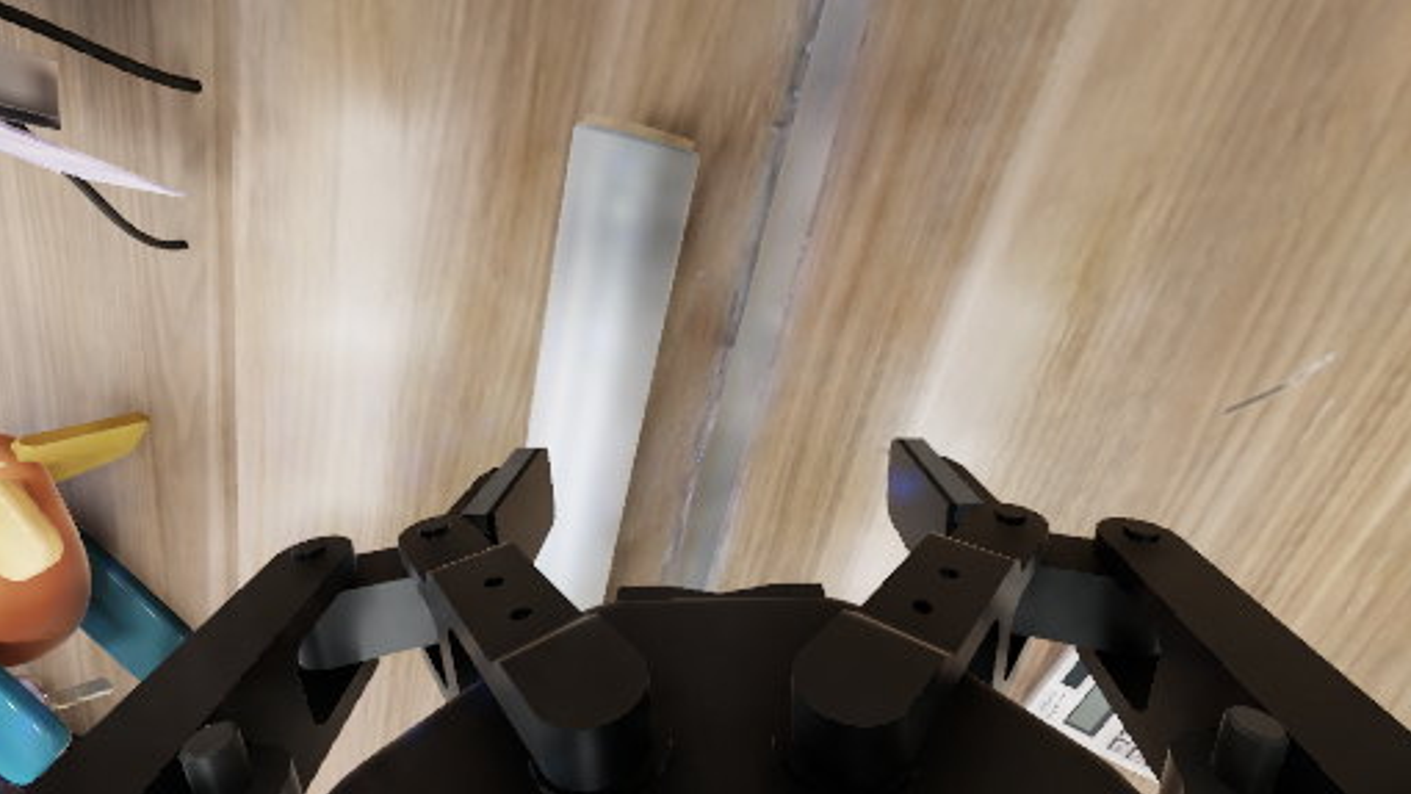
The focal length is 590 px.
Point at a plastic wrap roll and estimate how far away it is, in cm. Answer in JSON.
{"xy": [582, 408], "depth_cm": 22.7}
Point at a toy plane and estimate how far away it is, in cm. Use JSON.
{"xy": [51, 585], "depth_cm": 36.3}
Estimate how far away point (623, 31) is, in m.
0.23
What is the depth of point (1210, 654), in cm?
7.1
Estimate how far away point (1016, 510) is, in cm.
10.1
